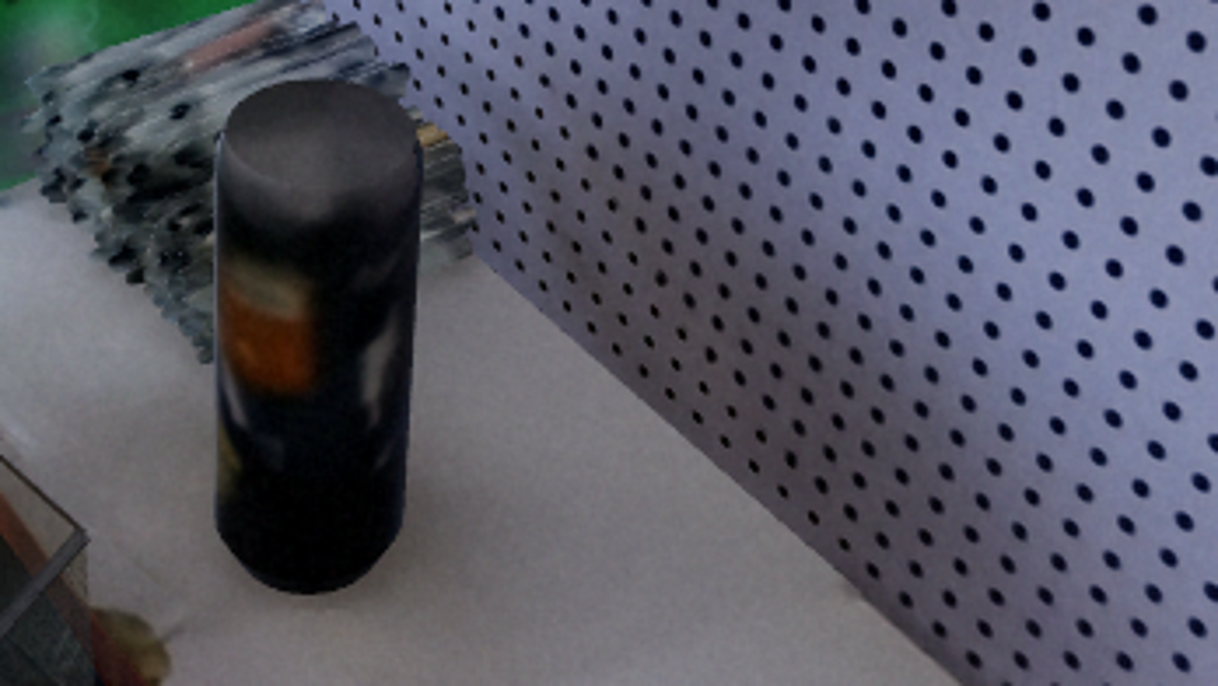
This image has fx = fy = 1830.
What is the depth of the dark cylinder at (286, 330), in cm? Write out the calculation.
Actual size ≈ 6.6 cm
Endpoints: (213, 330), (413, 330)
Size in the image = 413 - 213 = 200 px
Distance = focal length · actual size / size in the image = 1830 · 6.6 / 200 = 60.4 cm
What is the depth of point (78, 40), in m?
0.822
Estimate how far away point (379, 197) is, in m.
0.563
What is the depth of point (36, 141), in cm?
83.3
